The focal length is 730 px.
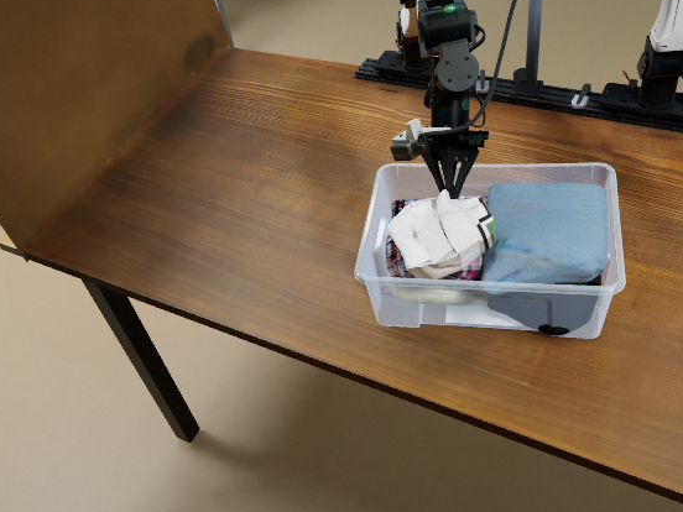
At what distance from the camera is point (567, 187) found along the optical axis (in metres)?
1.160

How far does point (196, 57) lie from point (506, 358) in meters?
1.177

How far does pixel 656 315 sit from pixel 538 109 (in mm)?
566

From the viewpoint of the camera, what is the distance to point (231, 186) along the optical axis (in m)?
1.523

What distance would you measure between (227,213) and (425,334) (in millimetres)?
506

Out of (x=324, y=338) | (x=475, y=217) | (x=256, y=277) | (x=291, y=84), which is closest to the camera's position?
(x=475, y=217)

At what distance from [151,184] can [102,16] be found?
38.1 centimetres

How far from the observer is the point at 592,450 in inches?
39.99

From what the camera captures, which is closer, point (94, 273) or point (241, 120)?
point (94, 273)

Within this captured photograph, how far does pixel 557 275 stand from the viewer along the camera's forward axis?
1.092 m

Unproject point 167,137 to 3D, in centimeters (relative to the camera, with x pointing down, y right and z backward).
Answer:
(-27.5, -40.5, -167.9)

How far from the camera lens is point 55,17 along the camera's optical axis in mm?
1452

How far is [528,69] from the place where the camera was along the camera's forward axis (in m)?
1.527

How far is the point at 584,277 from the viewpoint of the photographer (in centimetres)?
108.7

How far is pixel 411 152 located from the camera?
105.9 cm

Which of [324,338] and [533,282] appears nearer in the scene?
[533,282]

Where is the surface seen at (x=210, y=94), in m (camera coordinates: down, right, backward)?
(-0.396, -0.321, -1.777)
